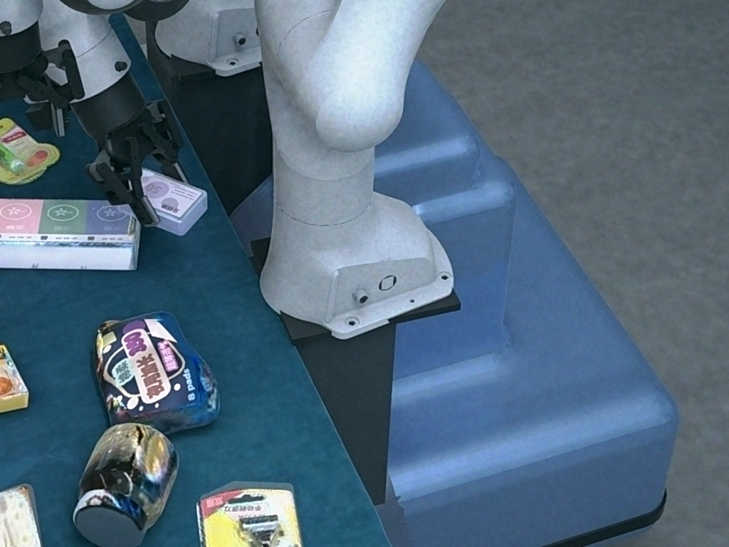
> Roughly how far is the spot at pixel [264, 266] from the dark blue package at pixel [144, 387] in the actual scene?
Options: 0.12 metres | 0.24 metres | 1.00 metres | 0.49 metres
0.24 metres
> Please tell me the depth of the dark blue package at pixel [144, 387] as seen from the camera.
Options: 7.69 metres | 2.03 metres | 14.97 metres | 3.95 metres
2.03 metres
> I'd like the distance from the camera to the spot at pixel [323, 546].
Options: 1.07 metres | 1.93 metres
1.93 metres
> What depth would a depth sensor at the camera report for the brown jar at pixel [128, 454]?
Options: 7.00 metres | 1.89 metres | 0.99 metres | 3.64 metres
1.89 metres
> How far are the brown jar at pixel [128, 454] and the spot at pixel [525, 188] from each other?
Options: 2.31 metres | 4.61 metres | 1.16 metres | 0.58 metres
1.16 metres
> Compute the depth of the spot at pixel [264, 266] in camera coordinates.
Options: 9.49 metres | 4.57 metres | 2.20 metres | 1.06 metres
2.20 metres
